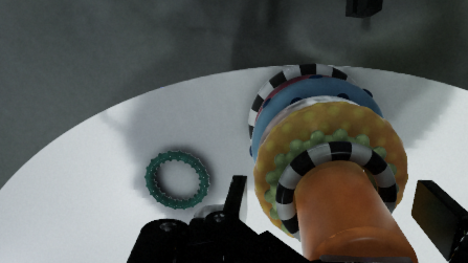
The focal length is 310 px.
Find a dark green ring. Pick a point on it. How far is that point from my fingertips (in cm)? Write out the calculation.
Where the fingertips would meet: pixel (326, 184), depth: about 17.1 cm
Dark green ring: pixel (187, 159), depth: about 28.3 cm
Ahead = object depth - fingertip depth = 28.3 - 17.1 = 11.2 cm
Right of the fingertips: about -10.6 cm
Down from the fingertips: about -1.3 cm
Straight-line distance = sqrt(ahead^2 + right^2 + down^2) = sqrt(11.2^2 + (-10.6)^2 + (-1.3)^2) = 15.5 cm
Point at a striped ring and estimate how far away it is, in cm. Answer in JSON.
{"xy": [352, 153], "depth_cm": 13.9}
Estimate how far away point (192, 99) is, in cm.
27.3
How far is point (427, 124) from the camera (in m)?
0.278
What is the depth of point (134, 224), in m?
0.324
